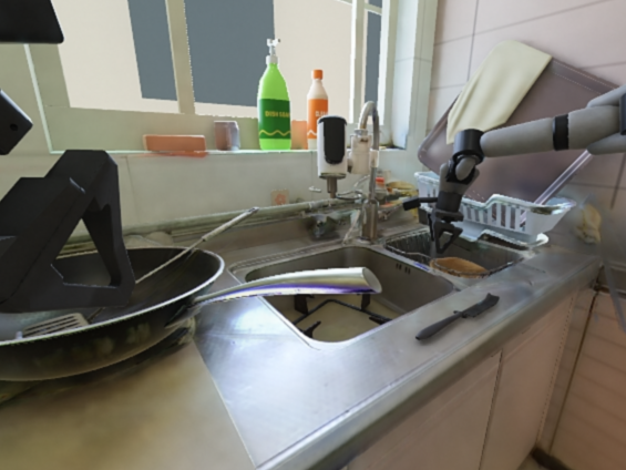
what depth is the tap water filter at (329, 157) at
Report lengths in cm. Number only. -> 64.2
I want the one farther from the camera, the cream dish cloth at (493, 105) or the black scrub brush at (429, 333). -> cream dish cloth
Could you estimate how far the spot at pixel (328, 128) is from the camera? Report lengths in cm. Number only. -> 64.3
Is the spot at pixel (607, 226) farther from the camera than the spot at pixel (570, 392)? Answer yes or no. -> No.
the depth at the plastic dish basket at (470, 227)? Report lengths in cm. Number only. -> 91.3
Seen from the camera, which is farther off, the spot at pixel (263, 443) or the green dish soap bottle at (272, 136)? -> green dish soap bottle at (272, 136)
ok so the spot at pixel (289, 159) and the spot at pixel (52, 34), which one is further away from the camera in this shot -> spot at pixel (289, 159)
